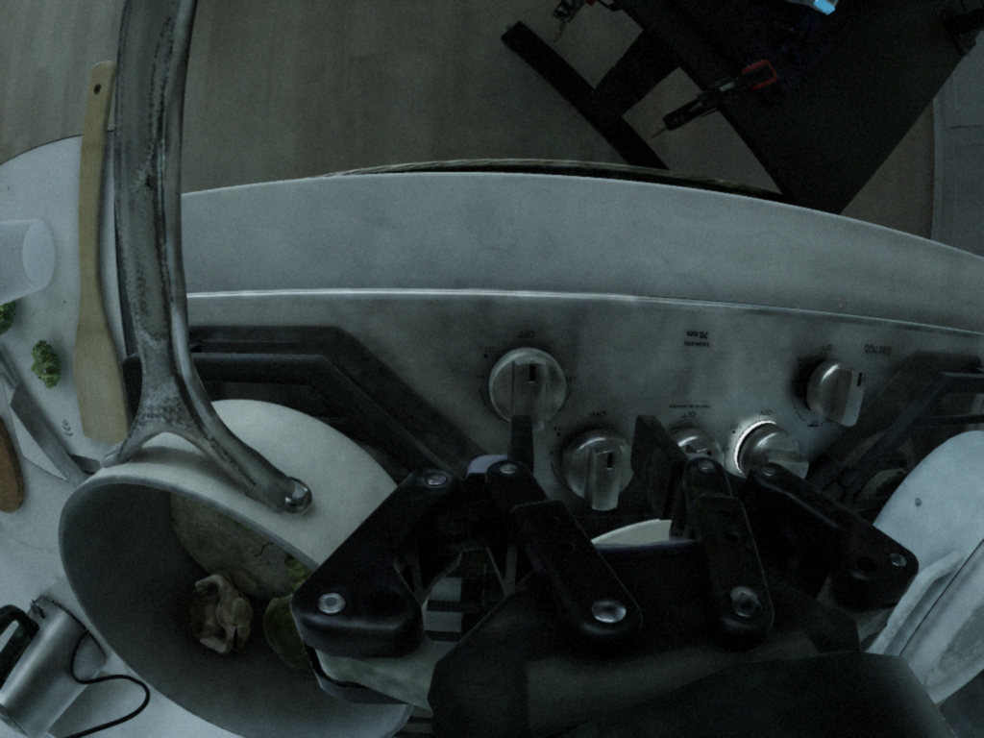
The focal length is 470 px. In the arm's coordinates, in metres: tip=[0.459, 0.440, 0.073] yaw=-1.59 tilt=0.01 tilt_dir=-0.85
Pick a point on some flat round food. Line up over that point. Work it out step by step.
Flat round food: at (194, 539)
Spot straight below the gripper: (552, 360)
Offset right in the image ≈ -0.236 m
Offset up in the image ≈ -0.124 m
Image right, in the arm's axes = (cos(yaw), sin(yaw)) = (cos(-1.59), sin(-1.59)) = (-0.019, -1.000)
Image up, in the arm's axes = (-sin(yaw), cos(yaw)) = (1.000, -0.019)
Move = offset right * image right + offset up * image up = -0.236 * (-0.019, -1.000) + (-0.124) * (1.000, -0.019) = (-0.120, 0.238) m
Goal = tip + move = (0.459, 0.440) + (-0.120, 0.238) = (0.339, 0.678) m
Length of the move = sqrt((-0.120)^2 + 0.238^2) = 0.267 m
Lined up to begin with (within 0.02 m)? 0.267 >= 0.02, so no
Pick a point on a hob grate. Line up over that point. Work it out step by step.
Hob grate: at (889, 442)
Spot straight below the gripper: (552, 360)
Offset right in the image ≈ 0.269 m
Offset up in the image ≈ -0.054 m
Image right, in the arm's axes = (cos(yaw), sin(yaw)) = (cos(-1.59), sin(-1.59)) = (-0.019, -1.000)
Image up, in the arm's axes = (-sin(yaw), cos(yaw)) = (1.000, -0.019)
Move = offset right * image right + offset up * image up = 0.269 * (-0.019, -1.000) + (-0.054) * (1.000, -0.019) = (-0.059, -0.268) m
Goal = tip + move = (0.459, 0.440) + (-0.059, -0.268) = (0.400, 0.172) m
Length of the move = sqrt((-0.059)^2 + (-0.268)^2) = 0.274 m
Lined up to begin with (within 0.02 m)? 0.274 >= 0.02, so no
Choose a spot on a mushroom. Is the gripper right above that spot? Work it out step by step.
Mushroom: at (209, 611)
Spot straight below the gripper: (552, 360)
Offset right in the image ≈ -0.212 m
Offset up in the image ≈ -0.152 m
Image right, in the arm's axes = (cos(yaw), sin(yaw)) = (cos(-1.59), sin(-1.59)) = (-0.019, -1.000)
Image up, in the arm's axes = (-sin(yaw), cos(yaw)) = (1.000, -0.019)
Move = offset right * image right + offset up * image up = -0.212 * (-0.019, -1.000) + (-0.152) * (1.000, -0.019) = (-0.148, 0.215) m
Goal = tip + move = (0.459, 0.440) + (-0.148, 0.215) = (0.311, 0.655) m
Length of the move = sqrt((-0.148)^2 + 0.215^2) = 0.261 m
Lined up (within 0.02 m)? 0.261 >= 0.02, so no
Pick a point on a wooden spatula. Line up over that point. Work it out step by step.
Wooden spatula: at (106, 387)
Spot straight below the gripper: (552, 360)
Offset right in the image ≈ -0.334 m
Offset up in the image ≈ -0.033 m
Image right, in the arm's axes = (cos(yaw), sin(yaw)) = (cos(-1.59), sin(-1.59)) = (-0.019, -1.000)
Image up, in the arm's axes = (-sin(yaw), cos(yaw)) = (1.000, -0.019)
Move = offset right * image right + offset up * image up = -0.334 * (-0.019, -1.000) + (-0.033) * (1.000, -0.019) = (-0.027, 0.335) m
Goal = tip + move = (0.459, 0.440) + (-0.027, 0.335) = (0.432, 0.775) m
Length of the move = sqrt((-0.027)^2 + 0.335^2) = 0.336 m
Lined up to begin with (within 0.02 m)? 0.336 >= 0.02, so no
